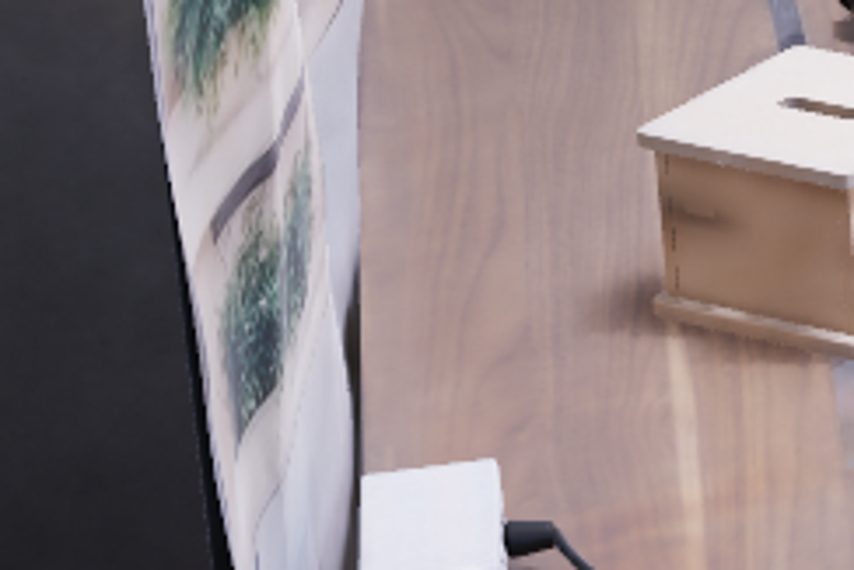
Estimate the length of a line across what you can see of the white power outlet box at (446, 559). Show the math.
Physical size: about 7.4 cm
Edges: (360, 565), (507, 556)
Size in the image = sqrt((507 - 360)^2 + (565 - 556)^2) = 147 px
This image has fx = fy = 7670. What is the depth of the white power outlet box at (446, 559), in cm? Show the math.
Depth = focal length * physical size / size in the image = 7670 * 7.4 / 147 = 386.1 cm
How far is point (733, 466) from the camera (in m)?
4.060
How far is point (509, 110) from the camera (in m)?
4.582
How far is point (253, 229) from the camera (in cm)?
376.0
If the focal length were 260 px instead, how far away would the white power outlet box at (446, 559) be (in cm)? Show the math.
Depth = focal length * physical size / size in the image = 260 * 7.4 / 147 = 13.1 cm
